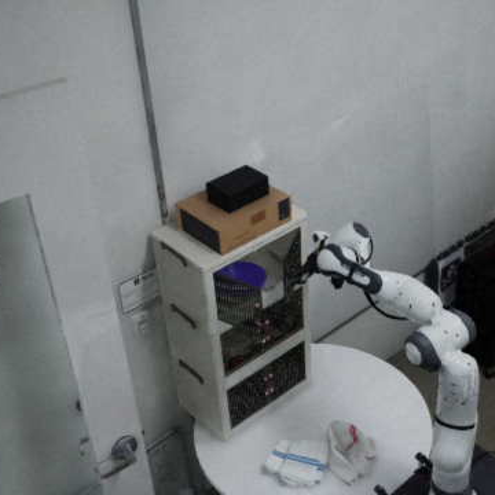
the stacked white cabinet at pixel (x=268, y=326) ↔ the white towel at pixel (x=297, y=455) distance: 0.48 metres
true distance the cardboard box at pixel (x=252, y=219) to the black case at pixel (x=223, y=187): 0.14 metres
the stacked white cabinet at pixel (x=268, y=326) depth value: 2.88 metres
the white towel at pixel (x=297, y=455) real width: 0.22 metres
